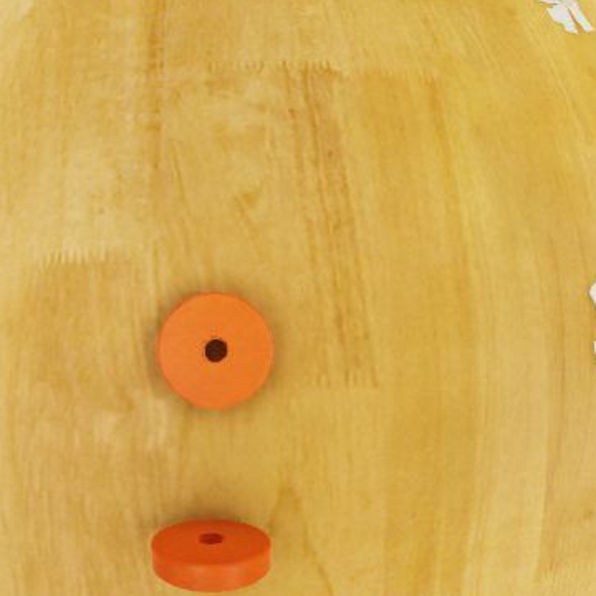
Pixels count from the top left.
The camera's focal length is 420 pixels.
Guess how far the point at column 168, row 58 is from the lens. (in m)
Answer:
0.157 m
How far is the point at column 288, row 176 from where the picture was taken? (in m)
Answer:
0.153 m
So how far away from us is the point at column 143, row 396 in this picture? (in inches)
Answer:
5.3 in
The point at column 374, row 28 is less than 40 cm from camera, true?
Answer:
yes
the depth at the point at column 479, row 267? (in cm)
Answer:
15.8 cm
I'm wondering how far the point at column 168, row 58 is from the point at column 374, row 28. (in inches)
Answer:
3.8 in
